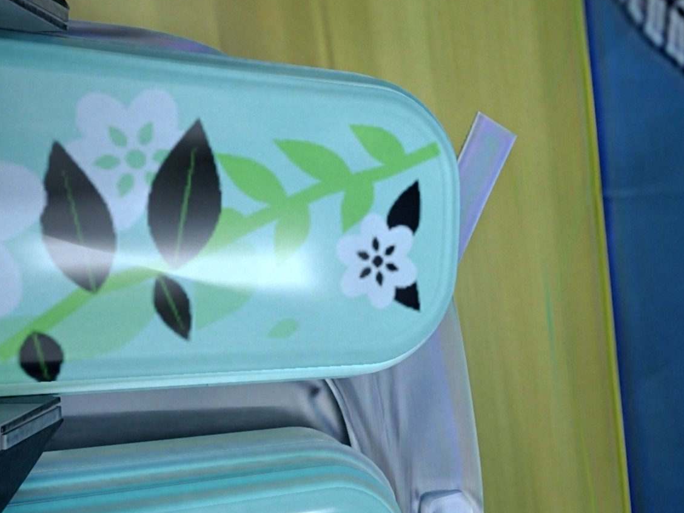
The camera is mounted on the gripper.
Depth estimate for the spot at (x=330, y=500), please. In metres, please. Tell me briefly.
I'd say 0.180m.
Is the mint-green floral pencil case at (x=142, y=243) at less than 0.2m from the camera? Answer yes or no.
yes
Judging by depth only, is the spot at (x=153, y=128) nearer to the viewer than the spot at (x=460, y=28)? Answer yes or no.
yes
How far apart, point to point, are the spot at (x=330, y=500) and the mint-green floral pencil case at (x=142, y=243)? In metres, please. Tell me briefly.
0.086m
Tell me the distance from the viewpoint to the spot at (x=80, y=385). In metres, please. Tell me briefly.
0.144m, roughly.
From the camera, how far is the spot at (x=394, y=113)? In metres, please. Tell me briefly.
I'd say 0.161m.
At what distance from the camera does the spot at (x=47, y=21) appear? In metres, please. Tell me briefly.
About 0.140m.
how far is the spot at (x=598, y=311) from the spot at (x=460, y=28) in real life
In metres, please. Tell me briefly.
0.152m
